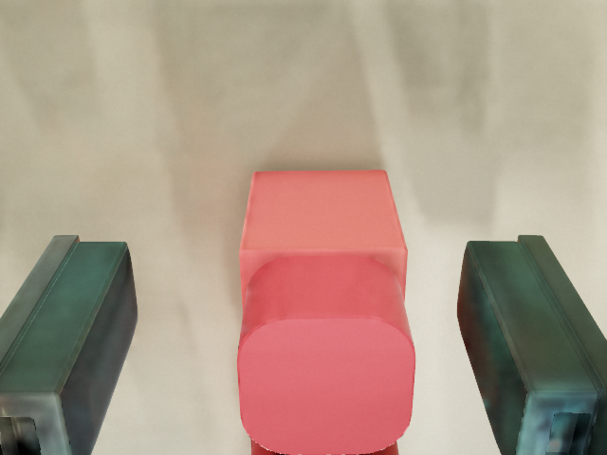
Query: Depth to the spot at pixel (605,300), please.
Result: about 0.178 m
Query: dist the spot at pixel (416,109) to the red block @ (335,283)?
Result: about 0.055 m
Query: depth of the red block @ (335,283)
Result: about 0.119 m
